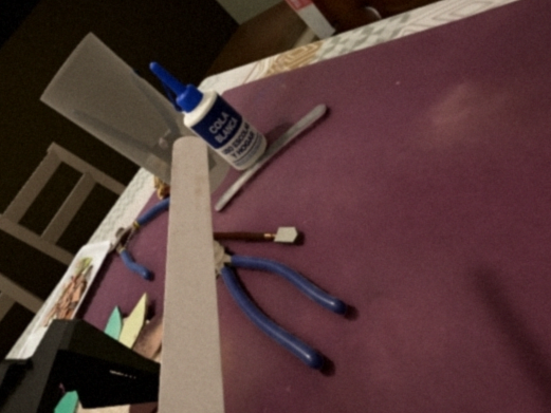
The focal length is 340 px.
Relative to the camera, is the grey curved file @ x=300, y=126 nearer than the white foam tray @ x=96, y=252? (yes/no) Yes
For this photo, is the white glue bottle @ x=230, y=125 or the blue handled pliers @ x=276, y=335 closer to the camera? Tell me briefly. Should be the blue handled pliers.
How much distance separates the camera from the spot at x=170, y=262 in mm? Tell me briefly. Roughly 132 millimetres from the viewpoint.
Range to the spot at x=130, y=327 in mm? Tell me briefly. Looks like 393 millimetres.
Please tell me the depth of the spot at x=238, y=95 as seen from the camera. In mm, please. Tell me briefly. Somewhere near 600 millimetres.
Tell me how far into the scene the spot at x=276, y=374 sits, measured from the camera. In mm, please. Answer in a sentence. Its depth is about 268 millimetres.
